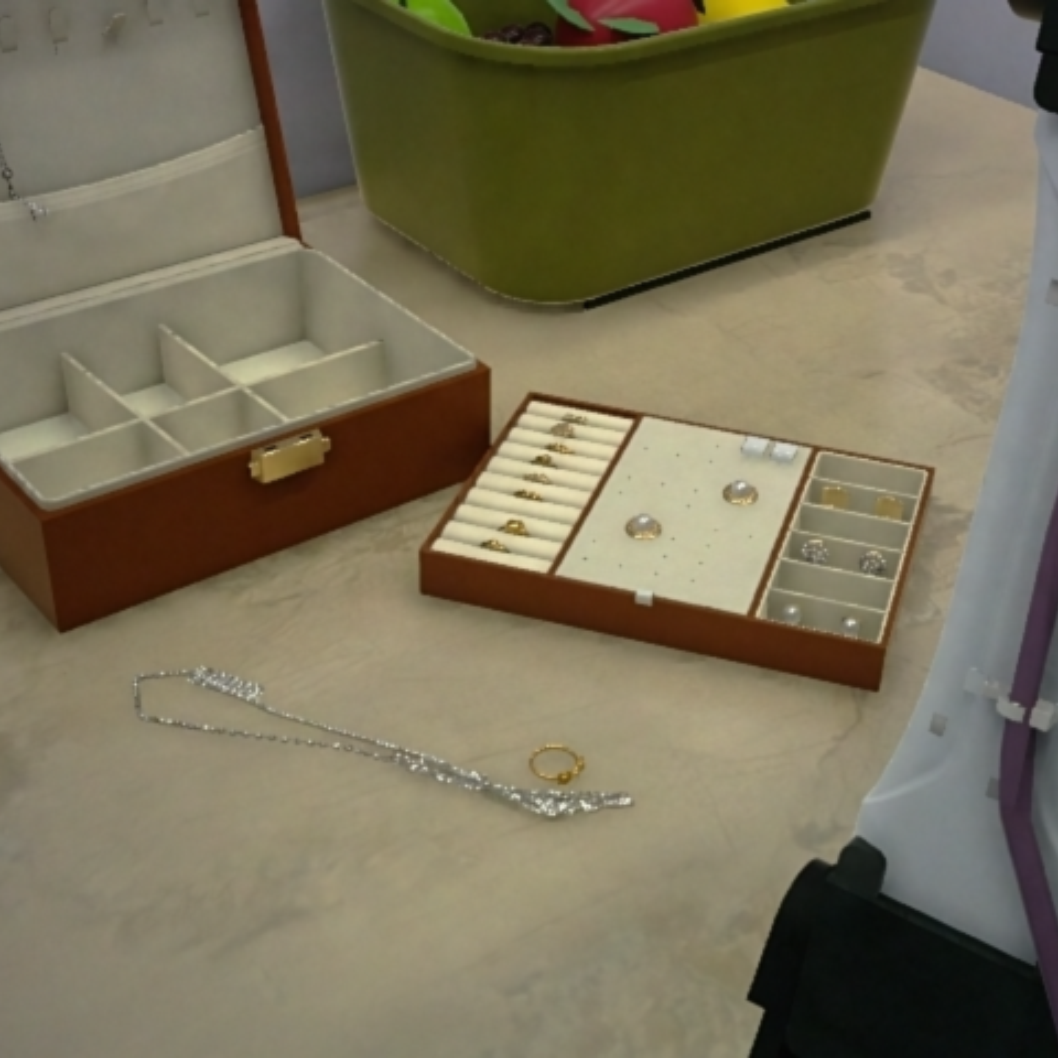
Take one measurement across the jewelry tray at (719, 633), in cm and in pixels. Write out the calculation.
True size ≈ 21.2 cm
Edges: (463, 484), (910, 581)
Apparent size = √((910 - 463)² + (581 - 484)²) = 457 px
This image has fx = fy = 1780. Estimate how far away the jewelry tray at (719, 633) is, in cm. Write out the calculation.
Depth = focal length × true size / apparent size = 1780 × 21.2 / 457 = 82.6 cm
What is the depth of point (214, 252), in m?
0.943
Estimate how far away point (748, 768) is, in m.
0.712
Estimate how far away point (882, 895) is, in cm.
41.7
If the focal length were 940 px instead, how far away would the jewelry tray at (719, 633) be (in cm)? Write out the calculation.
Depth = focal length × true size / apparent size = 940 × 21.2 / 457 = 43.6 cm
